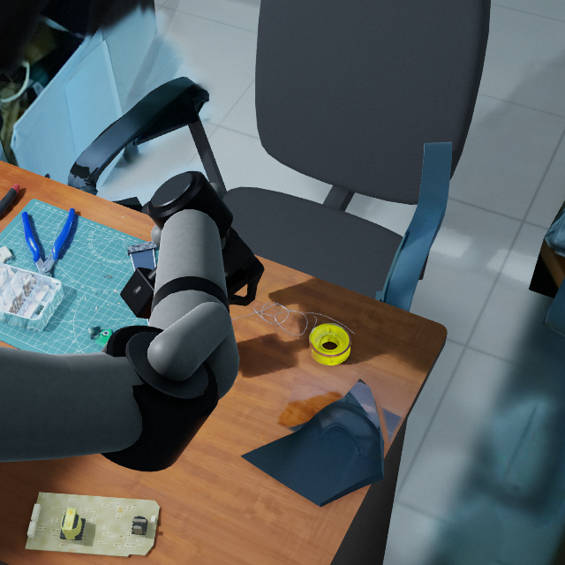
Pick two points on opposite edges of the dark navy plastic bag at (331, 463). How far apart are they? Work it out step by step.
Physical span ≈ 9.4 cm
Edge pixels: (306, 423), (350, 492)
Span in pixels = sqrt((350 - 306)^2 + (492 - 423)^2) = 82 px
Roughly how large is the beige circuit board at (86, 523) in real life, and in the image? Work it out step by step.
Physical span ≈ 13.3 cm
Edge pixels: (31, 520), (156, 529)
Span in pixels = sqrt((156 - 31)^2 + (529 - 520)^2) = 125 px
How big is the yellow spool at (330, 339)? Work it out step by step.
Physical span ≈ 5.2 cm
Edge pixels: (330, 323), (330, 365)
Span in pixels = 365 - 323 = 42 px
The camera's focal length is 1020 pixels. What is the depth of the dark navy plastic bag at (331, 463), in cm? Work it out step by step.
Depth = focal length * physical span / span in pixels = 1020 * 9.4 / 82 = 116.9 cm
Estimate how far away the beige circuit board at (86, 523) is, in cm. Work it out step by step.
Depth = focal length * physical span / span in pixels = 1020 * 13.3 / 125 = 108.5 cm
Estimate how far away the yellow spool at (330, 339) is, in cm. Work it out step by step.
Depth = focal length * physical span / span in pixels = 1020 * 5.2 / 42 = 126.3 cm
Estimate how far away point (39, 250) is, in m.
1.32
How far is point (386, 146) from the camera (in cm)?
171.1
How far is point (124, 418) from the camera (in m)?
0.66
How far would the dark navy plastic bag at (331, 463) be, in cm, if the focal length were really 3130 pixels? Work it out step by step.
Depth = focal length * physical span / span in pixels = 3130 * 9.4 / 82 = 358.8 cm
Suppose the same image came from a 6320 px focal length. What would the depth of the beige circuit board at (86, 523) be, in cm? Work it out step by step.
Depth = focal length * physical span / span in pixels = 6320 * 13.3 / 125 = 672.4 cm
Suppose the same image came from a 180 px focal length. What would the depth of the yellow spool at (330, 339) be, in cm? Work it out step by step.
Depth = focal length * physical span / span in pixels = 180 * 5.2 / 42 = 22.3 cm
